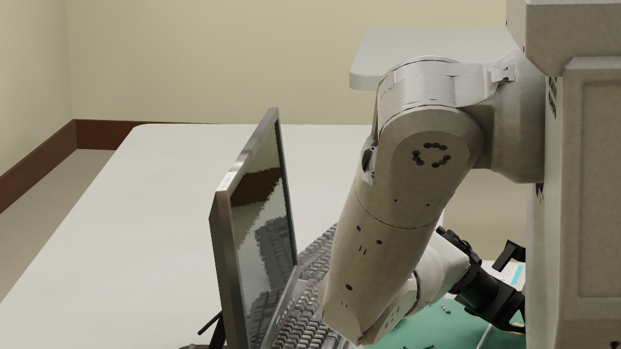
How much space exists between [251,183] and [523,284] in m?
0.654

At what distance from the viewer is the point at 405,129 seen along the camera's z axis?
6.432 feet

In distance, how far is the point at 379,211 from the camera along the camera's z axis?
81.80 inches

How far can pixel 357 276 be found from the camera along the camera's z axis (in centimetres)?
218.1

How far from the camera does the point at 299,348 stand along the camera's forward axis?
9.127ft

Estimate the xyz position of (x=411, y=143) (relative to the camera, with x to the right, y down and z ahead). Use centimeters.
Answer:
(11.3, -3.5, 197.0)

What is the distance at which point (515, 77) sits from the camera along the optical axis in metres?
1.957

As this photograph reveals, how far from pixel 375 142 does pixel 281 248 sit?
2.432ft

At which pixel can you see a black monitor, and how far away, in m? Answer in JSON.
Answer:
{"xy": [248, 239], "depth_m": 2.577}

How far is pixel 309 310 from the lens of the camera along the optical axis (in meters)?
2.940

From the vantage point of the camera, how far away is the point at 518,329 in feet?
9.377

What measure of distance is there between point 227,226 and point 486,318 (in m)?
0.566

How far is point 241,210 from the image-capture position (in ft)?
8.326

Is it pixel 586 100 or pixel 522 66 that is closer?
pixel 586 100

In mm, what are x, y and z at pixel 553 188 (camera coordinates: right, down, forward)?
(257, 14, 1859)

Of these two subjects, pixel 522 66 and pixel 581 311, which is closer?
pixel 581 311

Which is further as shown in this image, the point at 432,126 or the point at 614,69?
the point at 432,126

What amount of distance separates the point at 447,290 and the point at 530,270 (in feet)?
1.893
